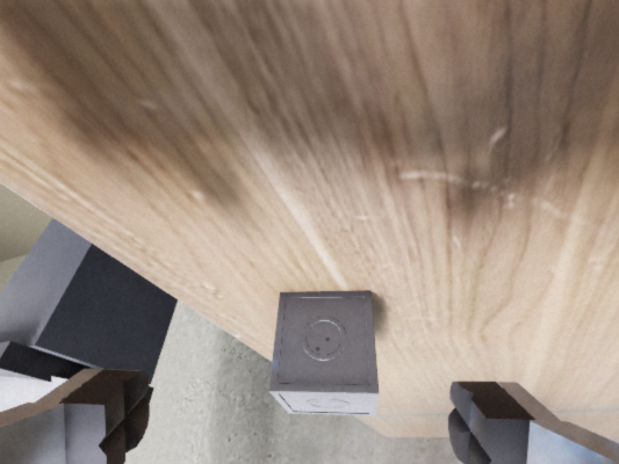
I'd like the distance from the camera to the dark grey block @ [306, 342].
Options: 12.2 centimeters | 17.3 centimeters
17.3 centimeters

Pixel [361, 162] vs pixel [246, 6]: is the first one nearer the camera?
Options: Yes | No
No

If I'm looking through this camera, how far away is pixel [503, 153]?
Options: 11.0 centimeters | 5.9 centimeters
11.0 centimeters

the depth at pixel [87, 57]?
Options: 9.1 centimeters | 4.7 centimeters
9.1 centimeters

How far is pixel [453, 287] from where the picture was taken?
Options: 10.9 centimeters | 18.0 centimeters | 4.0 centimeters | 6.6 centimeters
18.0 centimeters

